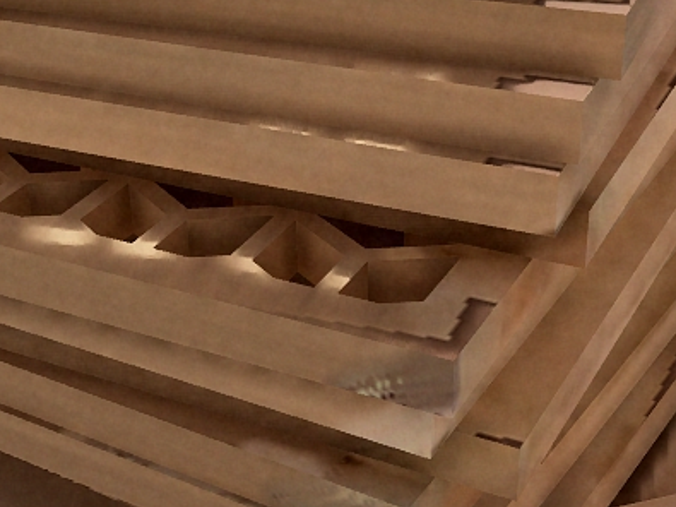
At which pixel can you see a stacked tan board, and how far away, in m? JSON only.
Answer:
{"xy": [43, 437], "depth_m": 0.437}

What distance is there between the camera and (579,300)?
429 mm

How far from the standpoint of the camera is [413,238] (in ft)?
1.346

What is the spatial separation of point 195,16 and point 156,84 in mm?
21

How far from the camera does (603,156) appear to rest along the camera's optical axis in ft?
1.294

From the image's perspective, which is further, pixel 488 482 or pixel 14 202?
pixel 14 202

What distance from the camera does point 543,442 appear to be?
38.8 centimetres

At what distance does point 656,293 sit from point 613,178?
150mm

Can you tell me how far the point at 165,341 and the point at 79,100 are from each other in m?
0.071

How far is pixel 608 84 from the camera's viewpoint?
1.213 ft

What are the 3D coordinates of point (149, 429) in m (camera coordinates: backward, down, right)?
(-0.414, 0.050, -0.054)

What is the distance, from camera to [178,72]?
390mm

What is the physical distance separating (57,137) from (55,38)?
0.092ft

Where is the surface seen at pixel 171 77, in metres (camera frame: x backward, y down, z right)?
(-0.392, -0.047, -0.045)

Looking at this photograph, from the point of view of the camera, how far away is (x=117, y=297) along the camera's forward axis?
385 mm

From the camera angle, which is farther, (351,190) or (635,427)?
(635,427)

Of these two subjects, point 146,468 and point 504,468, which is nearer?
point 504,468

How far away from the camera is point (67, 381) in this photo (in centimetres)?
42.7
